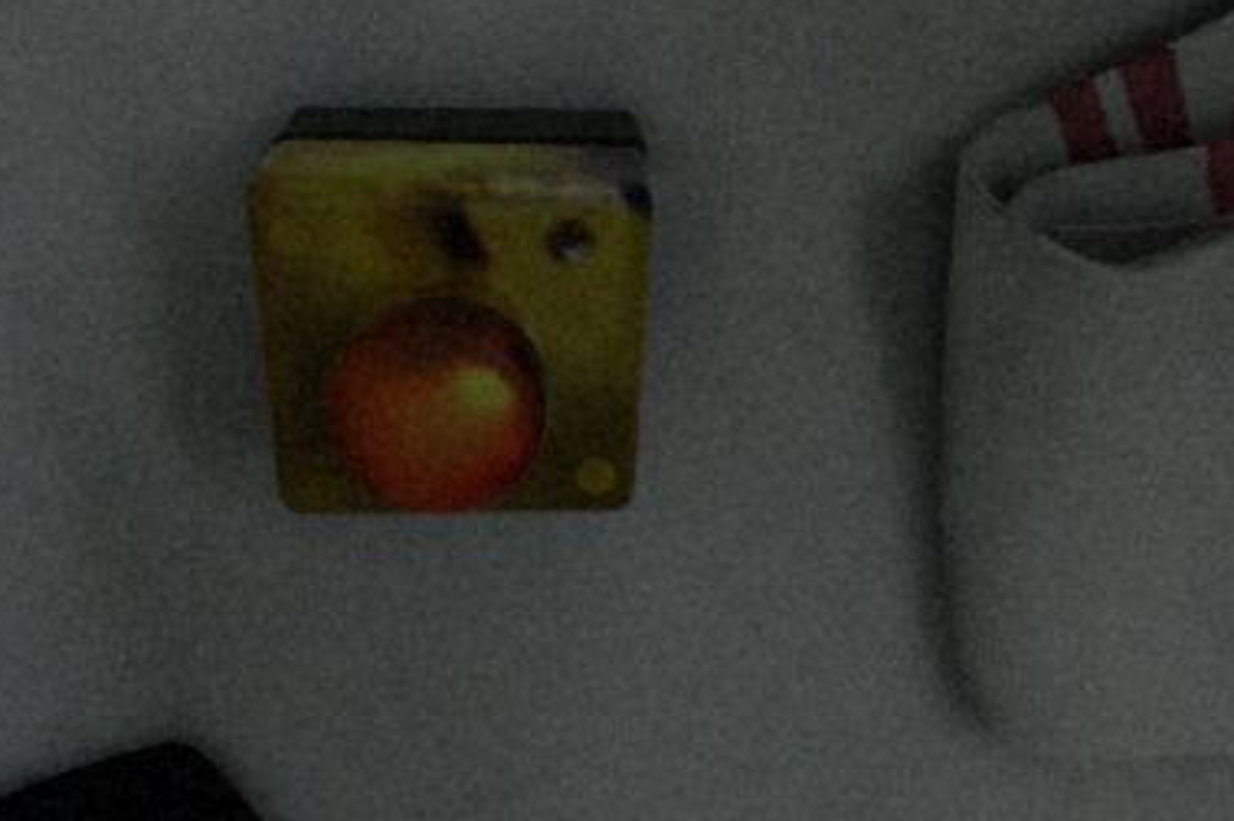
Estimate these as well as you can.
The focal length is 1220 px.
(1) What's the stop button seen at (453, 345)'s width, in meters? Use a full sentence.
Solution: For the stop button seen at (453, 345), the width is 0.072 m.
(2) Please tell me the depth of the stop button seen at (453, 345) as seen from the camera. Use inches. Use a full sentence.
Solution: Along the camera's viewing axis, the stop button seen at (453, 345) is 7.7 in out.
